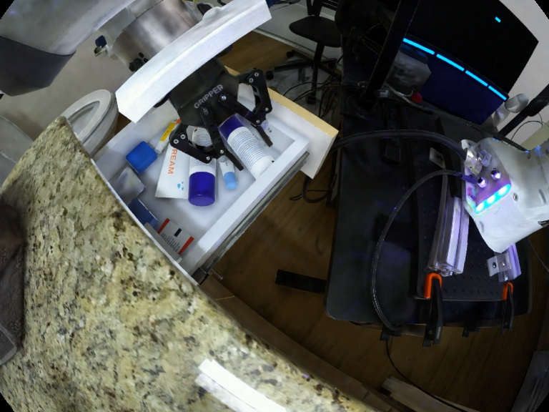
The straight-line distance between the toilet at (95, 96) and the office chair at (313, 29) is 1237 mm.
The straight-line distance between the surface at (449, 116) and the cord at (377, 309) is 378 mm.
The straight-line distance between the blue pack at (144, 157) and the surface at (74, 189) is 151 mm.
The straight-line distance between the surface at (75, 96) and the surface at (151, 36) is 1431 mm.
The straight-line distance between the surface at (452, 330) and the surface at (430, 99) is 1253 mm.
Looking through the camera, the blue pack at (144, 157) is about 317 mm away.
